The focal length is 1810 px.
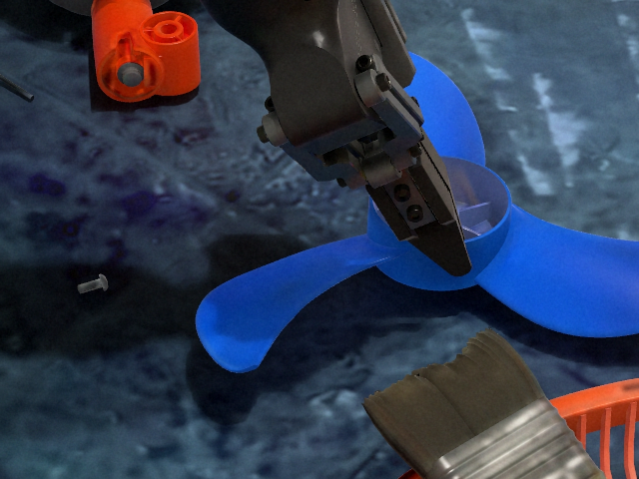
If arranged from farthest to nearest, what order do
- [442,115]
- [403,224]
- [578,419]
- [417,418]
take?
[442,115]
[403,224]
[578,419]
[417,418]

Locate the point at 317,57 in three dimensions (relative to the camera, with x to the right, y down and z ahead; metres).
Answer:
(-0.001, -0.053, 0.526)

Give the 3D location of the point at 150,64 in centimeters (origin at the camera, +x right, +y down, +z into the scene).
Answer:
(-6.5, -6.8, 70.1)

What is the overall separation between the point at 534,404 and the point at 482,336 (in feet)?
0.087

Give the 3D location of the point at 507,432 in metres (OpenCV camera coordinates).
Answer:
(0.054, 0.055, 0.520)

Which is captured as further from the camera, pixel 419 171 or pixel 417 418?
pixel 419 171

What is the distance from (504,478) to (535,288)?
12.6 centimetres

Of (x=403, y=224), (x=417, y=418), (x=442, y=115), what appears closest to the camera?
(x=417, y=418)

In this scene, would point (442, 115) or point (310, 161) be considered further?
point (442, 115)

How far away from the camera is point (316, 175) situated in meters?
0.562

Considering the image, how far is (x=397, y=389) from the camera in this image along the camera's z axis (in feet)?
1.709

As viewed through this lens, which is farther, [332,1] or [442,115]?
[442,115]

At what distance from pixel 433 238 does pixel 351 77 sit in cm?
9.8

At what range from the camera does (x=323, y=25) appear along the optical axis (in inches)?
20.82

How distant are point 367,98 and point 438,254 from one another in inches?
4.18

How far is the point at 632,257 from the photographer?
2.044 ft

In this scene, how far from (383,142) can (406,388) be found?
0.265 feet

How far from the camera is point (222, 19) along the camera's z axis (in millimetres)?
536

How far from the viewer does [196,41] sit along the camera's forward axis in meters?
0.704

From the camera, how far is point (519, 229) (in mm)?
638

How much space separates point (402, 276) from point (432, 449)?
13.3 cm

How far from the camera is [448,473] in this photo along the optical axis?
50.8 centimetres

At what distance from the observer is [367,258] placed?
62.4cm
